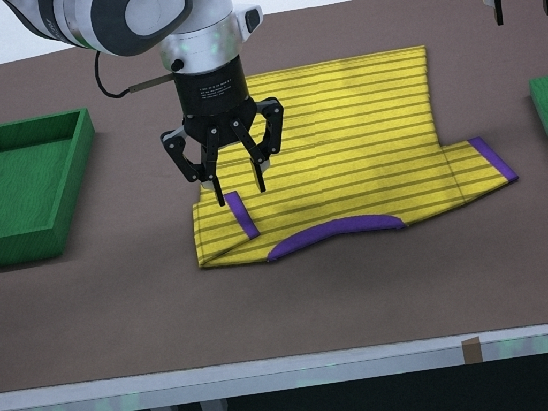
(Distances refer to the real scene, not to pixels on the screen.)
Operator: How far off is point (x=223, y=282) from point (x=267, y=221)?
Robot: roughly 0.11 metres
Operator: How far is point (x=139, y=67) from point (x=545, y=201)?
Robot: roughly 0.74 metres
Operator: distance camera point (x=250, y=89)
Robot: roughly 1.62 metres
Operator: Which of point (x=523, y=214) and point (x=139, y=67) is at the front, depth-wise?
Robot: point (x=523, y=214)
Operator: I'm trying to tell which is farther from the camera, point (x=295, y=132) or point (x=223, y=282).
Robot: point (x=295, y=132)
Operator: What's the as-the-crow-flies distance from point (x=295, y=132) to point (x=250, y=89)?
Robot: roughly 0.16 metres
